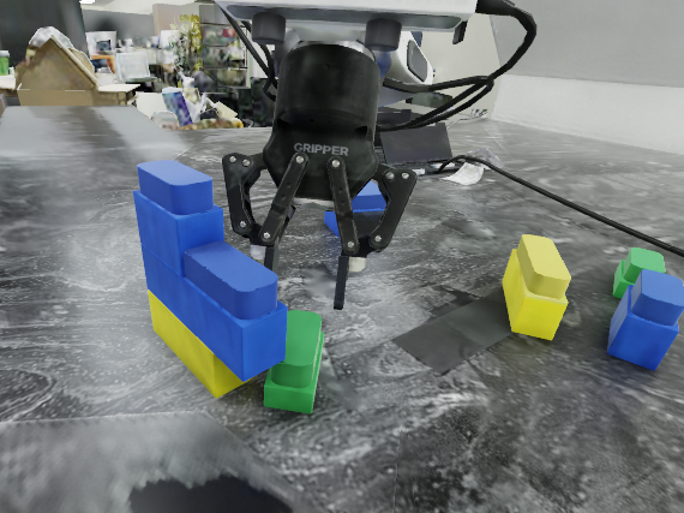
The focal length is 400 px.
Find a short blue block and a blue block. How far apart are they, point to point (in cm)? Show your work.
Short blue block: at (162, 226), depth ≈ 24.5 cm
Blue block: at (634, 316), depth ≈ 30.3 cm
Difference in the image plane ≈ 34.2 cm
Depth difference = 30.3 - 24.5 = 5.8 cm
Distance = √(difference in the image plane² + depth difference²) = √(34.2² + 5.8²) = 34.7 cm
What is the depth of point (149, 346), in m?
0.304
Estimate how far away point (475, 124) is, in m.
1.455
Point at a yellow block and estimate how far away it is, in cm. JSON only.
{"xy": [173, 334], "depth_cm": 28.8}
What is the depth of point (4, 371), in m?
0.274
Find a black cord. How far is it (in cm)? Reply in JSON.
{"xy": [659, 243], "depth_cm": 50.8}
